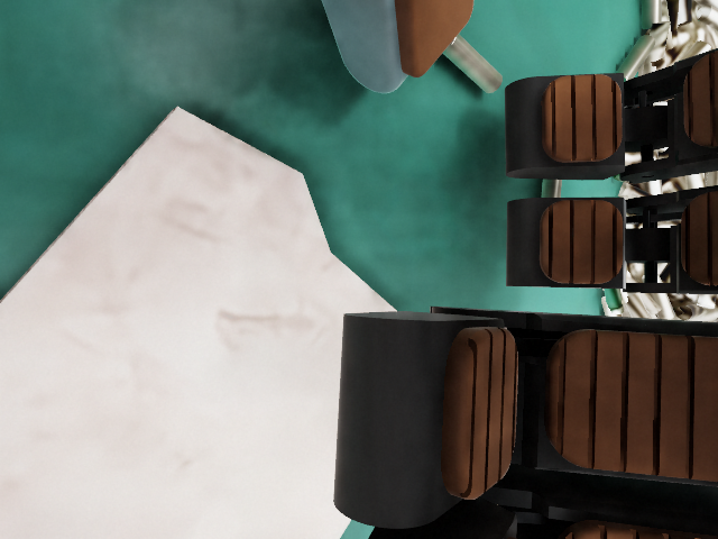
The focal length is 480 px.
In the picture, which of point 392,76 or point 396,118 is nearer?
point 392,76

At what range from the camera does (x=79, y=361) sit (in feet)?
0.248

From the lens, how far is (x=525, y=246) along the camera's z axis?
104mm

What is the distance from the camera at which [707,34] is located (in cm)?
15.3

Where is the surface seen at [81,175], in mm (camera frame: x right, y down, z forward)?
(-44, -15, 75)

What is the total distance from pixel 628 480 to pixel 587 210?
0.171 feet

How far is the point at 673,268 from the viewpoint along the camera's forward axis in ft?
0.322

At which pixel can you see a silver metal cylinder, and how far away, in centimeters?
[460, 53], 10.3 centimeters

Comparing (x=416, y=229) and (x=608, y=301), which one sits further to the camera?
(x=608, y=301)

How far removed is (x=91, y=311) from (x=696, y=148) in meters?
0.113

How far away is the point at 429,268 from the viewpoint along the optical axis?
4.58 inches

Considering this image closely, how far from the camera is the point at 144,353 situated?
81 millimetres

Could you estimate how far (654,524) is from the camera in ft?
0.198

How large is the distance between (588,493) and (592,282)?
0.047 m

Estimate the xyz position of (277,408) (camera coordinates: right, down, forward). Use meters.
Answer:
(-0.016, 0.028, 0.096)

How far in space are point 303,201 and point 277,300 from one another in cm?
2.0

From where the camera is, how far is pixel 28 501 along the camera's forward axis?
7.5cm

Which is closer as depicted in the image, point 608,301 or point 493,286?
point 493,286
